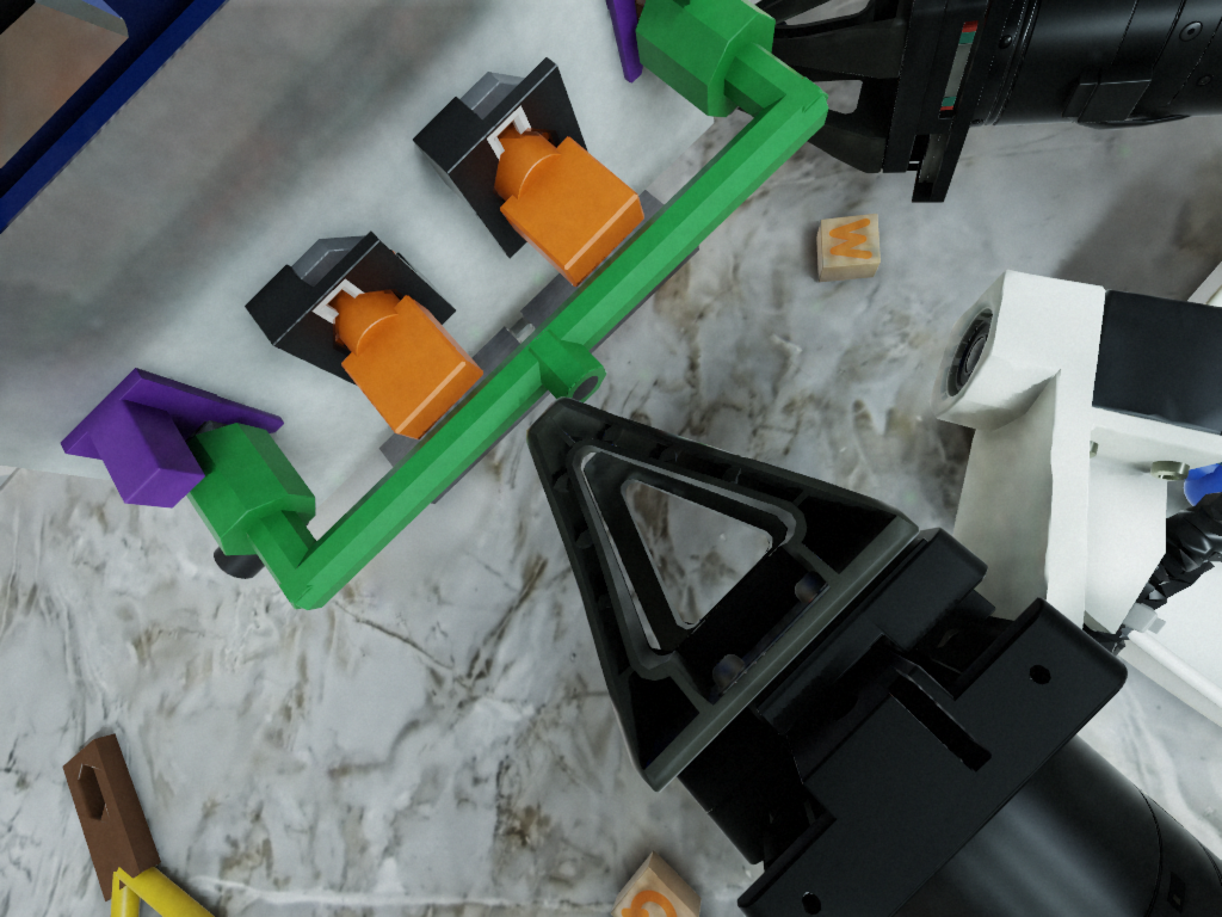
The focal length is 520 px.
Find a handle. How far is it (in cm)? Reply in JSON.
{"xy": [122, 834], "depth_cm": 30.7}
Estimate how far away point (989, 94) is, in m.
0.19
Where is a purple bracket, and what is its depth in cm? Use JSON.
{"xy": [158, 449], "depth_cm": 13.7}
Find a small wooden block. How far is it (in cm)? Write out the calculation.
Location: (861, 254)
Edge pixels: (846, 217), (850, 279)
Apparent span = sqrt((850 - 846)^2 + (279 - 217)^2) = 62 px
Actual span ≈ 3.2 cm
Depth = focal length * actual span / apparent span = 520 * 3.2 / 62 = 26.8 cm
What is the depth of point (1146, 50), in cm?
16.3
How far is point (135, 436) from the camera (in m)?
0.14
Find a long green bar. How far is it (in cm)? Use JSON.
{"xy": [723, 65], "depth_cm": 14.9}
